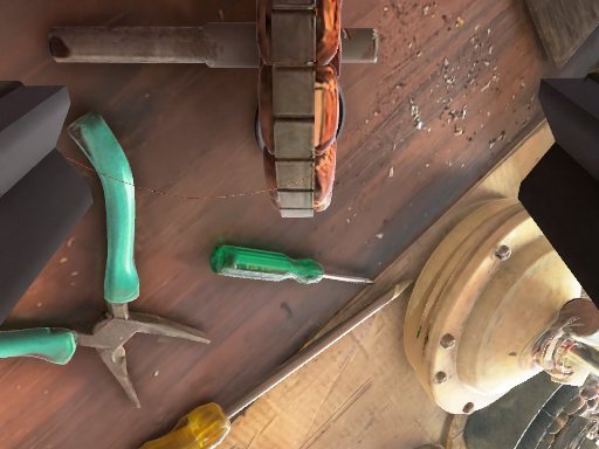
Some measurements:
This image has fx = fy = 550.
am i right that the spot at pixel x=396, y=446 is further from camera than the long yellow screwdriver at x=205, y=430 Yes.
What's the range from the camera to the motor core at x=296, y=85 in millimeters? 151
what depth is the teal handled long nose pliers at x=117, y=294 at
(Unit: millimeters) 263
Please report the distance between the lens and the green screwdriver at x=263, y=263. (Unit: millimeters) 304
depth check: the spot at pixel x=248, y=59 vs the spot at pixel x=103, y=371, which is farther spot at pixel x=103, y=371
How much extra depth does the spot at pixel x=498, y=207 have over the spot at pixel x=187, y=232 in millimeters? 117
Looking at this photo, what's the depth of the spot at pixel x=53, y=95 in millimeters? 85
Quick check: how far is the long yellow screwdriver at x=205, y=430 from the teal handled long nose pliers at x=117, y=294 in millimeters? 112
